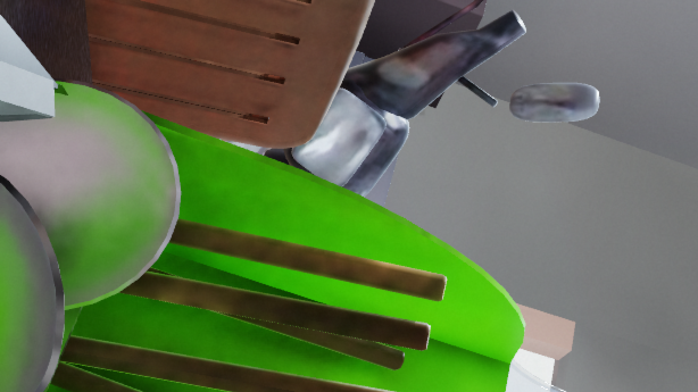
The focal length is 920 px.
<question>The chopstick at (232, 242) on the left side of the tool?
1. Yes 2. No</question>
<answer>2.</answer>
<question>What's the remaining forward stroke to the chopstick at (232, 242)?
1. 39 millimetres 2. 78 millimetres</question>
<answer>2.</answer>
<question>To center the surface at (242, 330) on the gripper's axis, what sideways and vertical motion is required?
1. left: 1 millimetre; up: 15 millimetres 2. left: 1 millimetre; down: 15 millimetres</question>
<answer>2.</answer>
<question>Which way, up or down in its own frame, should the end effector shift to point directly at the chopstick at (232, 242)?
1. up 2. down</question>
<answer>1.</answer>
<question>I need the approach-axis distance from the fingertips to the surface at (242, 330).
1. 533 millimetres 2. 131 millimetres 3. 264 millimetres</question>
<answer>2.</answer>
